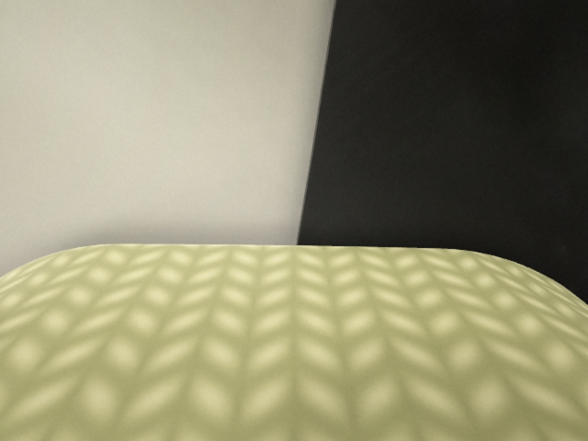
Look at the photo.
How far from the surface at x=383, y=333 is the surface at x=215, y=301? Looks like 0.020 m.
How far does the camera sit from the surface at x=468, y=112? 0.096 m.
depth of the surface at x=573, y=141 Around 0.098 m.
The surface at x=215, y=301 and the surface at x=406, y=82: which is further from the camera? The surface at x=406, y=82 is deeper.
